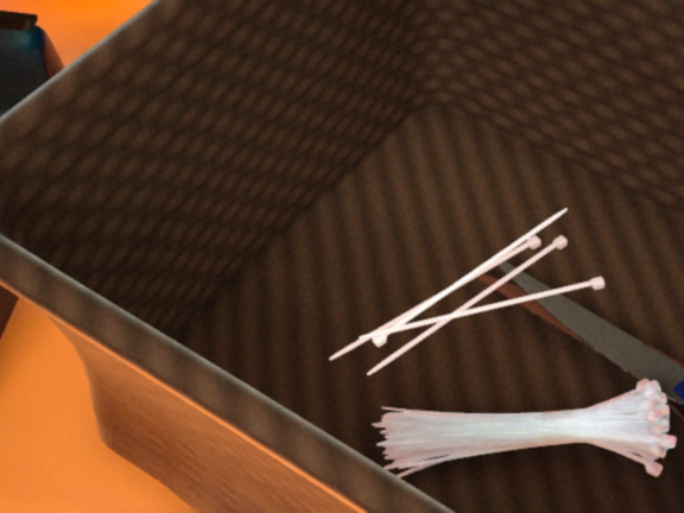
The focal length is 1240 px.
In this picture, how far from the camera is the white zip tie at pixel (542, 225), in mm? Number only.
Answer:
494
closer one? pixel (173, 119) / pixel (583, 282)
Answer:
pixel (173, 119)
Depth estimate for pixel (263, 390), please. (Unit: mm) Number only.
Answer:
465
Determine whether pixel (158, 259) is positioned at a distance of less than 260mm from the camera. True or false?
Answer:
false
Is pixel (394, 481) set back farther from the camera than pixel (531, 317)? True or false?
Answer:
false
